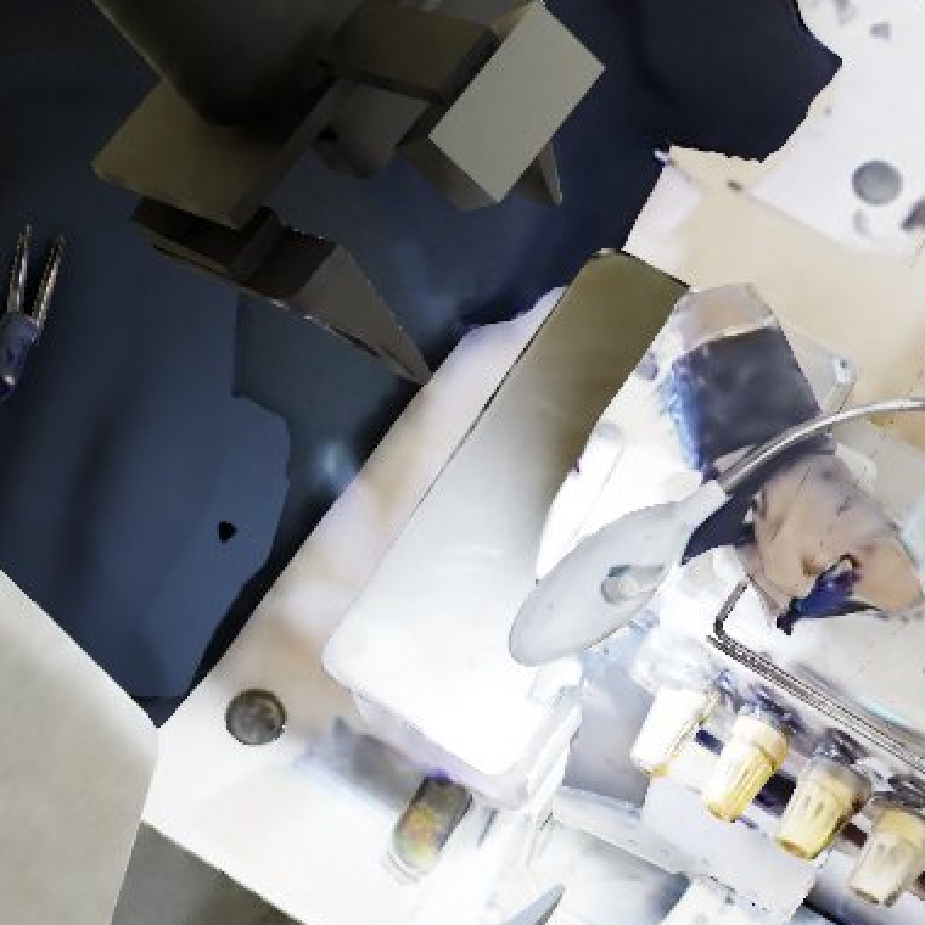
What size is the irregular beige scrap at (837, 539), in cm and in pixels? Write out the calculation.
Physical size ≈ 5.3 cm
Edge pixels: (742, 570), (900, 519)
Apparent size = √((900 − 742)² + (570 − 519)²) = 166 px
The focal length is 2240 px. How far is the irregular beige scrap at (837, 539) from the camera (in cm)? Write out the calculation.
Depth = focal length × physical size ÷ apparent size = 2240 × 5.3 ÷ 166 = 71.5 cm
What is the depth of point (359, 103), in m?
0.563
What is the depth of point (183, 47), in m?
0.544
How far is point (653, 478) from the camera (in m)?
0.731
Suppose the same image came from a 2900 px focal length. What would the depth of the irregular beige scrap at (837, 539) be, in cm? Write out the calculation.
Depth = focal length × physical size ÷ apparent size = 2900 × 5.3 ÷ 166 = 92.6 cm
